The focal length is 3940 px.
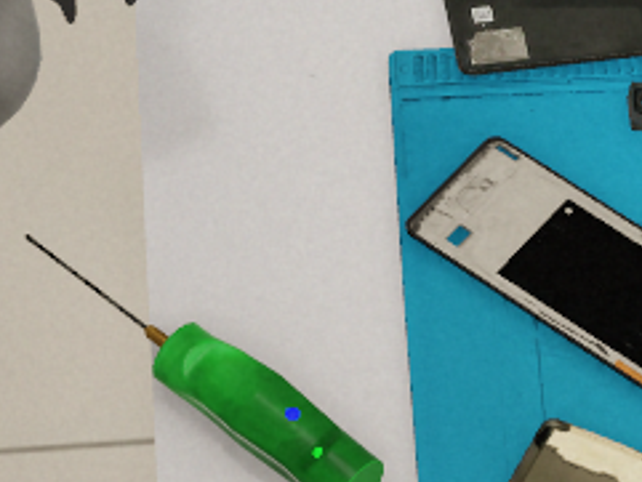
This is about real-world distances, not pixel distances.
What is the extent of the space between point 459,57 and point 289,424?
0.801 ft

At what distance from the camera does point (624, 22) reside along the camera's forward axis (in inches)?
76.19

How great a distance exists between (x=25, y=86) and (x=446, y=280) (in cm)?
43.2

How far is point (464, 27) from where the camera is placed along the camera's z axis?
1935 millimetres

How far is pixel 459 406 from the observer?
71.35 inches

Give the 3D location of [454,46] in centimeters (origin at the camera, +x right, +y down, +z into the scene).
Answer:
(6.5, -9.5, 192.6)

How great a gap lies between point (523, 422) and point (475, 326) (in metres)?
0.057

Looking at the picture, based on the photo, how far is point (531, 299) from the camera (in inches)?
72.46

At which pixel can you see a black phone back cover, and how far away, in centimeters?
(584, 17), 193.8 centimeters

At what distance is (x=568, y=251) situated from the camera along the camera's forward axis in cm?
185.5

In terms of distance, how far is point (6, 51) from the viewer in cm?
144.8

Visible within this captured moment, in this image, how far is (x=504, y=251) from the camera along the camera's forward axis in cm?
185.6

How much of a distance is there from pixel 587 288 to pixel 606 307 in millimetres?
13

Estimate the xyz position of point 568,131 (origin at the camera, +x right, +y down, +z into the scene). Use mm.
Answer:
(120, -53, 1900)

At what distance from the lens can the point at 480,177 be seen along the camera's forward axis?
188.1 cm
